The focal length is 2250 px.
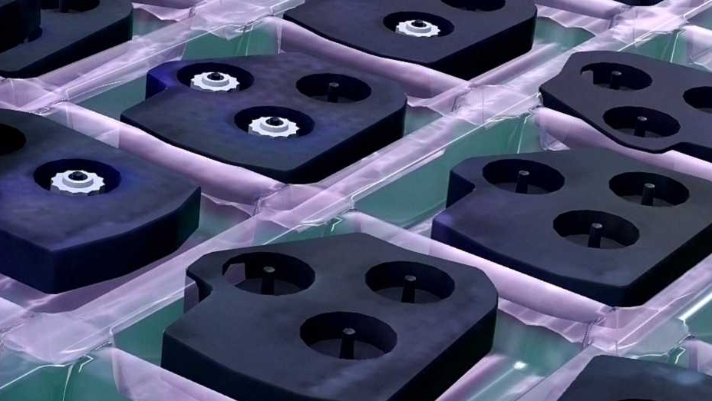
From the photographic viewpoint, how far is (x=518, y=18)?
423mm

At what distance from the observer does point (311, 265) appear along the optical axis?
0.322 m

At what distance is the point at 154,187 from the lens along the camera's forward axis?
341 mm

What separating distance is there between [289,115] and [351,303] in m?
0.068

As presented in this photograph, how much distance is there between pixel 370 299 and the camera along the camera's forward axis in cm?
31.5

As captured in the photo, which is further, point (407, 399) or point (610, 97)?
point (610, 97)

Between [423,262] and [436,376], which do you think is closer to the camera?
[436,376]

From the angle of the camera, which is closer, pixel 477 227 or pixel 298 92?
pixel 477 227

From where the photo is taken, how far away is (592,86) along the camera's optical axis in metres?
0.395

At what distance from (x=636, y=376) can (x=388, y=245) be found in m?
0.047

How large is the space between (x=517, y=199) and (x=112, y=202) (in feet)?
0.206

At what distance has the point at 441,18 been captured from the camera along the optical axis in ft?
1.376

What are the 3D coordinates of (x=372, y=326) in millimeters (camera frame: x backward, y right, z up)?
(-310, 2, -17)

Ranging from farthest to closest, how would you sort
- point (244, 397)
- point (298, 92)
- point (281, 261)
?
point (298, 92), point (281, 261), point (244, 397)

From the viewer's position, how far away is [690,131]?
38.0 centimetres

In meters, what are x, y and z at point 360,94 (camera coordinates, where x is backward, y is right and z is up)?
(-0.388, 0.001, 0.018)

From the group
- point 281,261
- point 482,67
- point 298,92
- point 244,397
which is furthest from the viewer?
point 482,67

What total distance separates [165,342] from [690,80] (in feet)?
0.454

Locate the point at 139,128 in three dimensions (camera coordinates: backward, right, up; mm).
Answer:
(-362, -35, 12)

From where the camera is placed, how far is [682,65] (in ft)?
1.339

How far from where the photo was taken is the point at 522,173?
0.356 metres

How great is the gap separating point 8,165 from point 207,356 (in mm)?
63

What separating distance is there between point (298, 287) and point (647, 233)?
0.184ft
